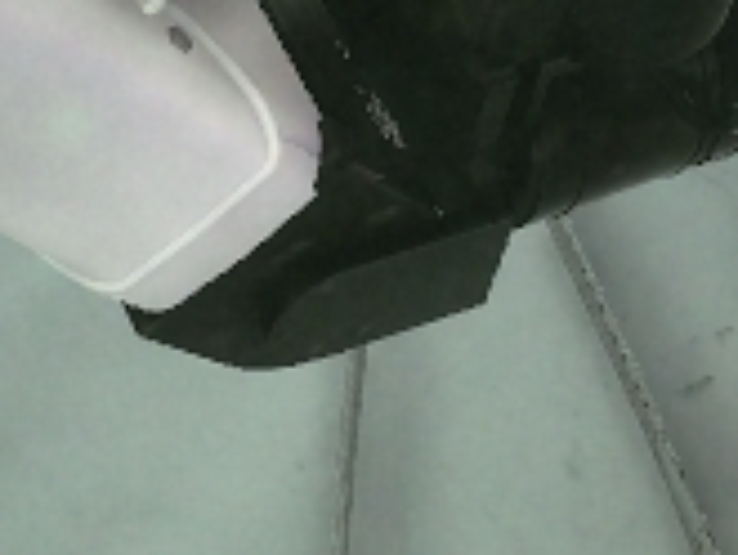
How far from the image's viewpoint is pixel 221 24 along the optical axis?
355 millimetres

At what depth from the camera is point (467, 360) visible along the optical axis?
597mm

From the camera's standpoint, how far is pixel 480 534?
0.57 meters

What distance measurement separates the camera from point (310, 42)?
1.306 feet

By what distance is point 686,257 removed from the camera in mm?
606

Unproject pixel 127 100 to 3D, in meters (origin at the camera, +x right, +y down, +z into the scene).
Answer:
(-0.042, -0.030, 0.329)

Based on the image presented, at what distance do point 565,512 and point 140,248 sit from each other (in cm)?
24.8

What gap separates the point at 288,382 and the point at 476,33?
0.781 feet

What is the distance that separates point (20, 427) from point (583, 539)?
0.586ft

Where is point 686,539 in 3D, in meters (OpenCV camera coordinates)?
(0.094, 0.077, 0.566)

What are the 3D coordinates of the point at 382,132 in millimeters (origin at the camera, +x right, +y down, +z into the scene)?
(3, -30, 400)

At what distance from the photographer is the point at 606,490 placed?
0.57 metres

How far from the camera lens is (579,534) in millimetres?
569

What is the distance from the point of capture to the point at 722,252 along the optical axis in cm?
60.6

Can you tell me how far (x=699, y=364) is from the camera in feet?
1.94
